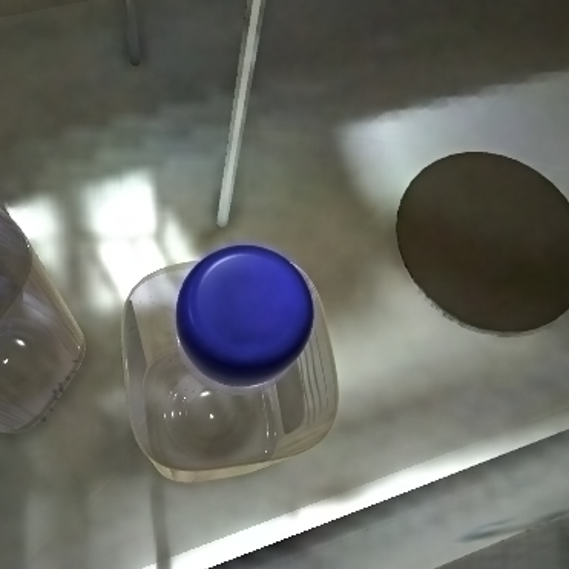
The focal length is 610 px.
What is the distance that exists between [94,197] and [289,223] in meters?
0.107

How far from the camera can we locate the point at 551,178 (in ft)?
1.233

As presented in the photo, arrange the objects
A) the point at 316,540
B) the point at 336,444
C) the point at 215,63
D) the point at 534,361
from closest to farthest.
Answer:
the point at 316,540
the point at 336,444
the point at 534,361
the point at 215,63

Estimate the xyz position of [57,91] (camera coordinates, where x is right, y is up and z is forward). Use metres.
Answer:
(-0.131, 0.112, 0.343)

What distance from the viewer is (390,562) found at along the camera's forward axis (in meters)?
0.182

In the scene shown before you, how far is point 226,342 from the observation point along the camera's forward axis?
126 mm

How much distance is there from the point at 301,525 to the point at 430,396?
9.3cm

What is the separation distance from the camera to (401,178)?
0.359 metres

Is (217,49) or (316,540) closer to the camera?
(316,540)

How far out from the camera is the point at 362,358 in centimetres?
32.0

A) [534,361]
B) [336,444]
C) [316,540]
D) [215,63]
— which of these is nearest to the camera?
[316,540]

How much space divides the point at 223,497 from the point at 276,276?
18.5 centimetres

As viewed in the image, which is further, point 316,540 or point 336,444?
point 336,444

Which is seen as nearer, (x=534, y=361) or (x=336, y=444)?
(x=336, y=444)

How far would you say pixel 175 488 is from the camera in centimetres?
28.4

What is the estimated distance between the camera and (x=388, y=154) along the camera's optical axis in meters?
0.364

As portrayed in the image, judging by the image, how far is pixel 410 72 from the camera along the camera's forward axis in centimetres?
38.6

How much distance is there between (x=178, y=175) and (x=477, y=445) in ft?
0.688

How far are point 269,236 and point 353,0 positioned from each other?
179mm

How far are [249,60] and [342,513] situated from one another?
0.201 m

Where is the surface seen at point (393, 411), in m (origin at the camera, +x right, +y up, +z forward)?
(0.054, -0.064, 0.313)

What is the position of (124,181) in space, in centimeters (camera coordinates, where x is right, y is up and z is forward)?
(-8.8, 5.7, 33.1)

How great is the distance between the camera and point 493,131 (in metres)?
0.381
